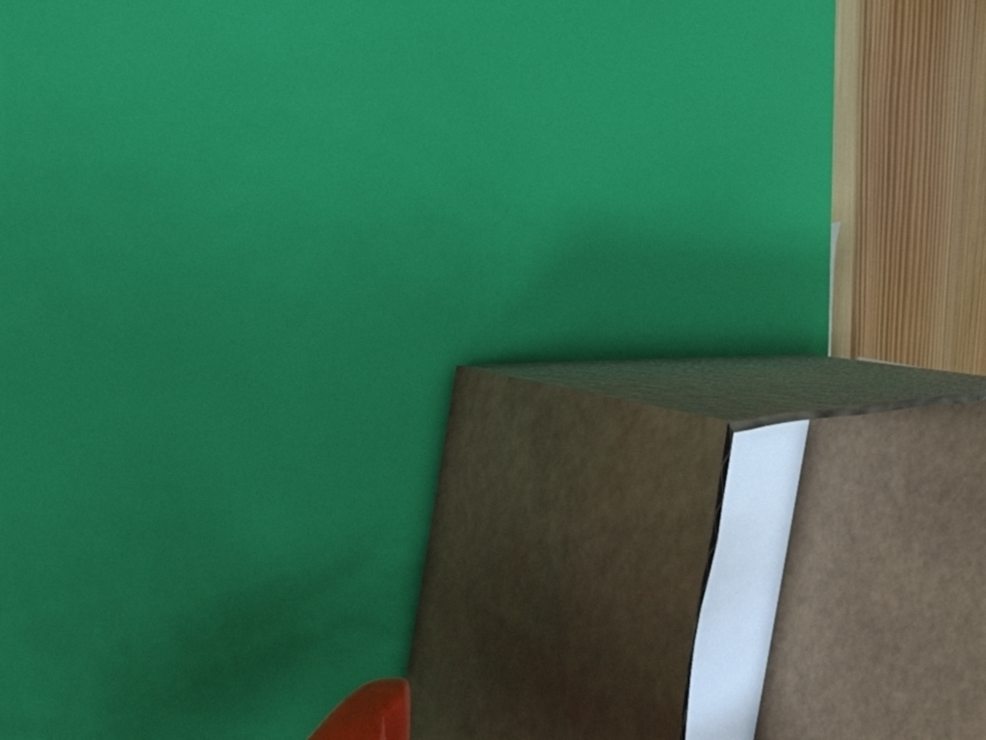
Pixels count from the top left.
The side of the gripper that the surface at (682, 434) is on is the right.
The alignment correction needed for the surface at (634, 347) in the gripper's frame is 27 millimeters to the right and 25 millimeters up.
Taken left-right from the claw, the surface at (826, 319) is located 84 millimeters to the right.
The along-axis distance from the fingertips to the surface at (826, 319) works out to 125 millimeters.
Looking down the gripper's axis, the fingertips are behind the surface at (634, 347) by 74 millimeters.
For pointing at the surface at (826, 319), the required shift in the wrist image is up.
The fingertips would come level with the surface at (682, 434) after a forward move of 6 millimeters.
